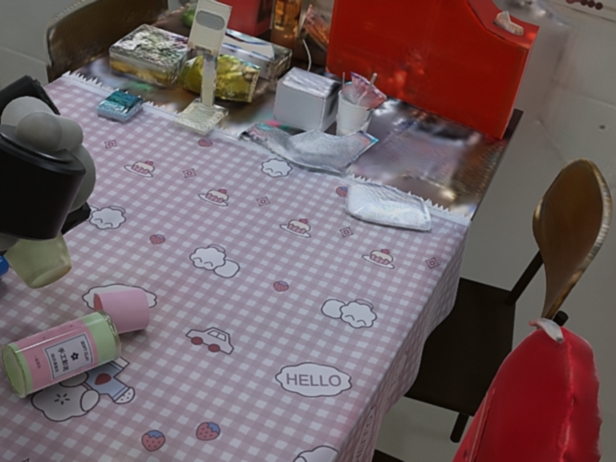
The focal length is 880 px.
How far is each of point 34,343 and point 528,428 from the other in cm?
65.0

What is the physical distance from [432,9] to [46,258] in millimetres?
1010

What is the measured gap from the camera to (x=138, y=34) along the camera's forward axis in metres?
1.865

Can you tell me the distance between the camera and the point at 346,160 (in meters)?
1.656

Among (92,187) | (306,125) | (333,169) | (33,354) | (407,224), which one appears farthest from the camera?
(306,125)

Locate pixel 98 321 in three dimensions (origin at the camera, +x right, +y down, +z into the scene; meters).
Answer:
(-0.272, 0.117, 1.145)

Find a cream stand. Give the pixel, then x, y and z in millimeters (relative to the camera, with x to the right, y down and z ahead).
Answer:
(199, 115), at (-211, -224, 1719)

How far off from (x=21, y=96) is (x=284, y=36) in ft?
3.811

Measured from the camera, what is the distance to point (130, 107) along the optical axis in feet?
5.545

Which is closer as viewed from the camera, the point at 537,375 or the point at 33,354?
the point at 33,354

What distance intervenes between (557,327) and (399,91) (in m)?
0.809

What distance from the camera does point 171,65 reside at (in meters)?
1.788

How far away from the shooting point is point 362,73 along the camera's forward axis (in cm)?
193.7

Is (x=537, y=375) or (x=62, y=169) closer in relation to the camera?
(x=62, y=169)

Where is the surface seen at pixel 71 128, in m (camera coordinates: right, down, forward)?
(-0.194, -0.084, 0.728)

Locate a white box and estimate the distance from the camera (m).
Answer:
(304, 90), 1.716 m

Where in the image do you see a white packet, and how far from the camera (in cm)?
(395, 205), 155.1 cm

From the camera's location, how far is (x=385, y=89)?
1927 millimetres

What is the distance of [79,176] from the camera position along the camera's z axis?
2.251ft

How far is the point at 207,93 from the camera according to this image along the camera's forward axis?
172.0 cm
